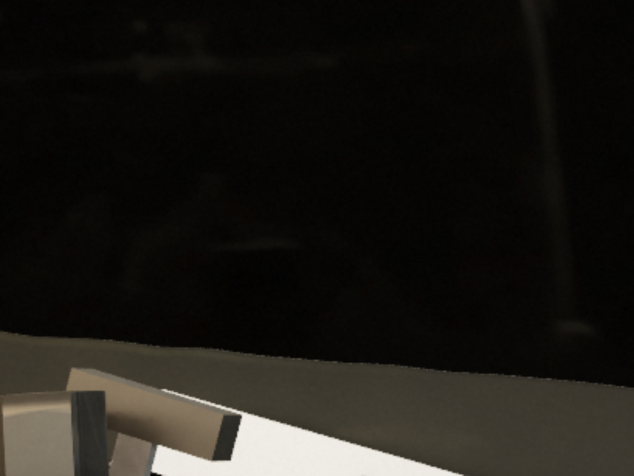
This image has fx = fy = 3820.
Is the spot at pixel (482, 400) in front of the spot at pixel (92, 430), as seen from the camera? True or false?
false
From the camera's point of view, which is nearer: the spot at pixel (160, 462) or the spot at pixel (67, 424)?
the spot at pixel (67, 424)
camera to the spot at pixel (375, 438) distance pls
224 centimeters
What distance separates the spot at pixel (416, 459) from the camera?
223 centimeters
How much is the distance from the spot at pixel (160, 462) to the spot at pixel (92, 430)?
31 centimeters
